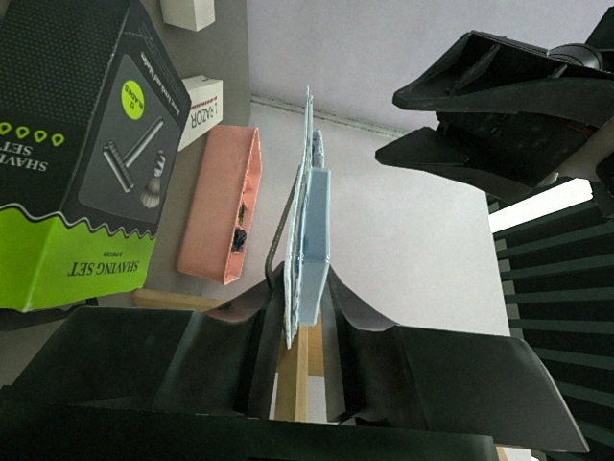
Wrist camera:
Input: Need depth of the pink divided organizer box at (x=201, y=245) from the camera. (in centimetres) Leave out the unit.
Output: 40
Input: Need depth of the point at (x=460, y=139) from the camera. (in centimetres) Leave out the unit.
Output: 23
Input: Need depth of the point at (x=543, y=91) from the camera. (in centimetres) Leave out the unit.
Output: 14
Input: Need depth of the point at (x=164, y=333) from the camera. (in centimetres) Leave out the unit.
Output: 3
Input: Need depth of the point at (x=299, y=357) from the camera. (in centimetres) Leave out the unit.
Output: 27
Input: Need depth of the point at (x=278, y=230) from the camera. (in centimetres) Leave out the unit.
Output: 10
